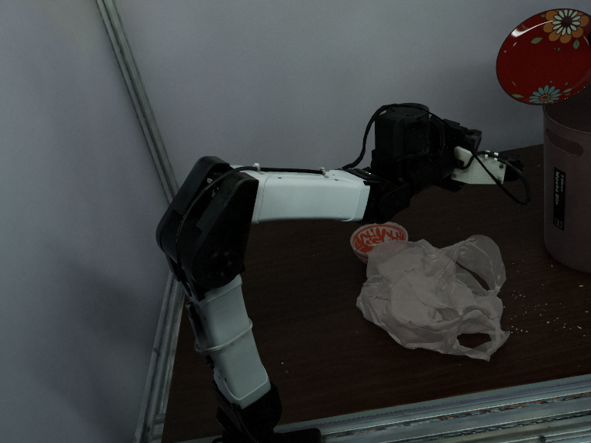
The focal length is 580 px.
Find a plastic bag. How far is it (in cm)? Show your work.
Location: (436, 286)
Endpoints: (356, 305), (497, 297)
Apparent size = sqrt((497 - 356)^2 + (305 - 297)^2) = 141 px
Physical size ≈ 24.6 cm
Depth = focal length * physical size / apparent size = 580 * 24.6 / 141 = 101.2 cm
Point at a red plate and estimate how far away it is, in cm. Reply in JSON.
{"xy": [527, 65], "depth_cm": 91.8}
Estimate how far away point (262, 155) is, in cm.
143.9
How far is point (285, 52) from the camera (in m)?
1.301
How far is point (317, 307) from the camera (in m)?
1.090
